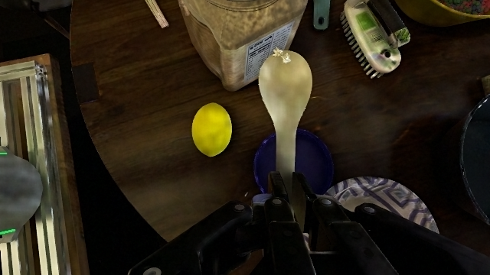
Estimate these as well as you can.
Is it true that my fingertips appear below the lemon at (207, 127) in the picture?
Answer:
Yes.
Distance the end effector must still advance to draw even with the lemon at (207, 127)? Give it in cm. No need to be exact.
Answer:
Approx. 11 cm.
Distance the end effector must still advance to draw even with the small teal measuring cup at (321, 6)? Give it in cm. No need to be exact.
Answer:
Approx. 22 cm.
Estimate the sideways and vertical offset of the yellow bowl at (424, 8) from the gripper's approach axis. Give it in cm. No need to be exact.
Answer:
Right 19 cm, then up 14 cm.
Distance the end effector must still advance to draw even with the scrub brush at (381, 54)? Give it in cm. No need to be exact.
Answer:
Approx. 17 cm.
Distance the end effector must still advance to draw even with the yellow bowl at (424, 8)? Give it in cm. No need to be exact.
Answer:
Approx. 18 cm.
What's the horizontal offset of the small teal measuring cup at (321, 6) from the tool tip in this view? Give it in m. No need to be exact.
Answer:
Right 0.08 m.
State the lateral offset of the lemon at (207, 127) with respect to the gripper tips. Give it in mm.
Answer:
Left 66 mm.
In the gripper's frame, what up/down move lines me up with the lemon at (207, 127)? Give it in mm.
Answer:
Up 13 mm.
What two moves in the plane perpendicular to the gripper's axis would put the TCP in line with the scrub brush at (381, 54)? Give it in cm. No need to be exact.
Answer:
Right 14 cm, then up 9 cm.
